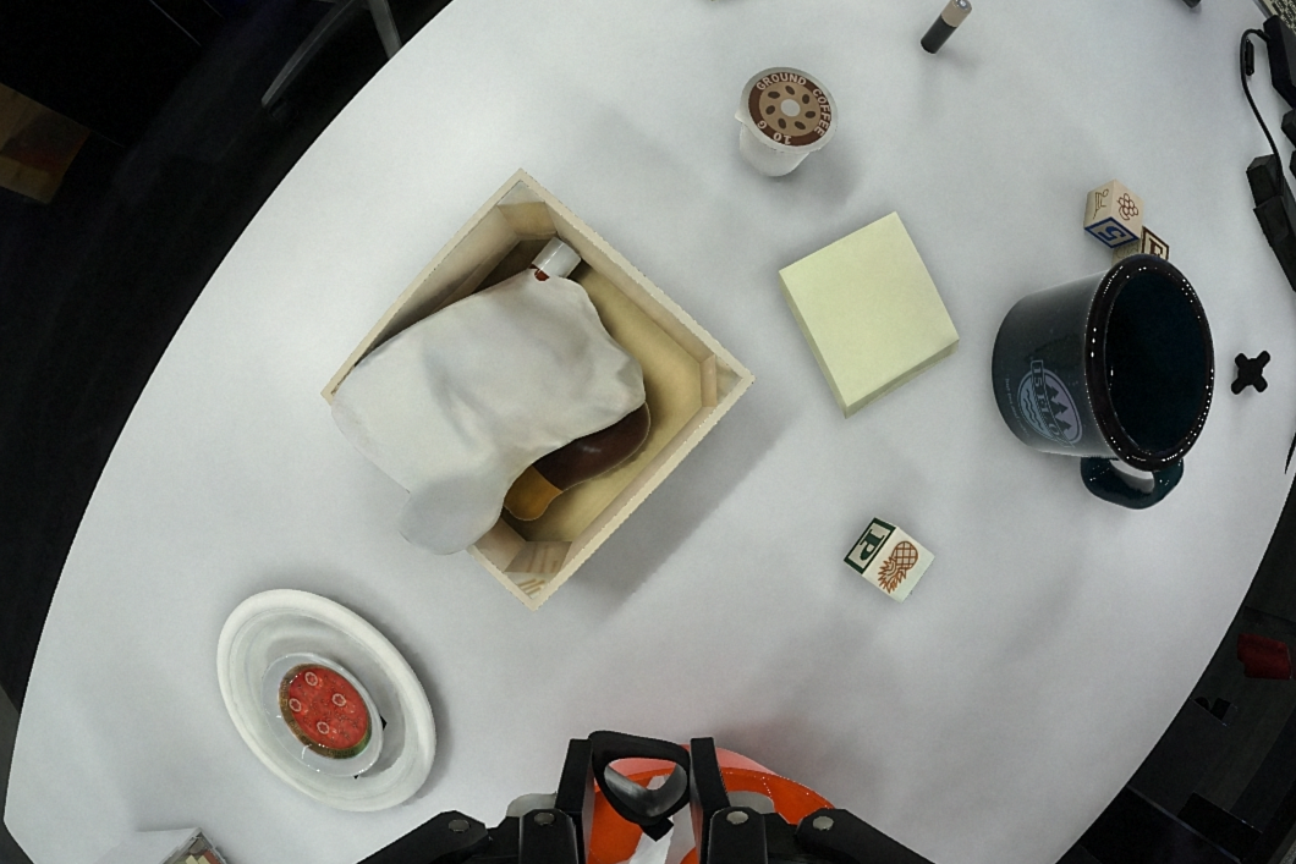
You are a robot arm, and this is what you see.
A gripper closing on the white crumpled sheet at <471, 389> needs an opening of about 7.8 cm.
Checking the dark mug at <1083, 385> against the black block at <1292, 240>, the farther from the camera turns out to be the black block.
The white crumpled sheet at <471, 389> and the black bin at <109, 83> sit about 157.3 cm from each other.
